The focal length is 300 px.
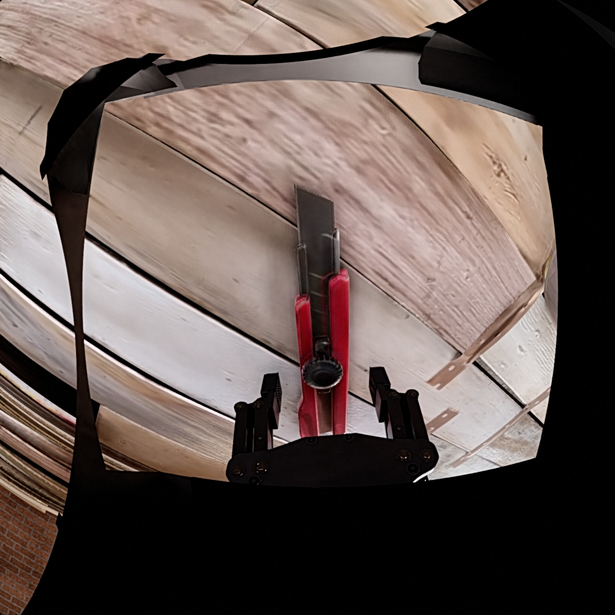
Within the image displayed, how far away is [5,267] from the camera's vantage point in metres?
0.14

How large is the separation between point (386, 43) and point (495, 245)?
17.3cm

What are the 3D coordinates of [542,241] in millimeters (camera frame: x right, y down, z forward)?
(150, -42, 147)

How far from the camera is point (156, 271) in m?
0.15

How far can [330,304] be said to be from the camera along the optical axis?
0.15m

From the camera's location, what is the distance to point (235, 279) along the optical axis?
0.15 meters

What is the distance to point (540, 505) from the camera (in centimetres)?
1.1

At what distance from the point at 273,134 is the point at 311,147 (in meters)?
0.02

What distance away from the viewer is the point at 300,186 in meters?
0.13

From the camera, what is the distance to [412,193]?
0.435 feet

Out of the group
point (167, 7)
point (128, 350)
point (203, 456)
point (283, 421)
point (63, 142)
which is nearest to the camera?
point (63, 142)

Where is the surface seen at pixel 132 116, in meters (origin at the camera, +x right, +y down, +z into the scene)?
(-0.080, -0.087, 0.100)

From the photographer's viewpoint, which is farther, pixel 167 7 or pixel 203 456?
pixel 203 456

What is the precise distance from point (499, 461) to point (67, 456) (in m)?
0.52

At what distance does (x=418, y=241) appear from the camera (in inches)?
5.73

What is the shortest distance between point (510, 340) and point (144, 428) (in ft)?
1.02

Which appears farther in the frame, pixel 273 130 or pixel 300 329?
pixel 300 329
